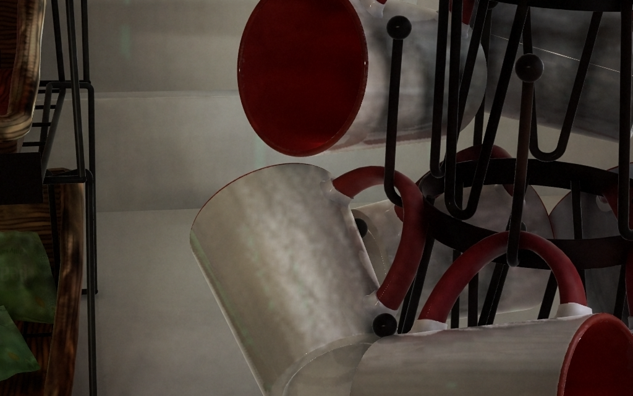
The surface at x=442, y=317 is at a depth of 0.562 metres.
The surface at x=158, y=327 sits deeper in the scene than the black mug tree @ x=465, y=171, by 0.212 metres.
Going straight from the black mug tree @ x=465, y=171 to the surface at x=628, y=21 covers 0.168 metres.
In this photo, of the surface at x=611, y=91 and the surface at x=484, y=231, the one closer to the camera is the surface at x=484, y=231.
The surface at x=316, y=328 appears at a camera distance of 0.563 metres.
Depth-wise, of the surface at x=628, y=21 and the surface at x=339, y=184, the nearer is the surface at x=628, y=21.
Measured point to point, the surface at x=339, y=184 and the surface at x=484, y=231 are 0.093 metres apart.
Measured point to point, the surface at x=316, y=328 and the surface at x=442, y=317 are 0.060 metres apart.
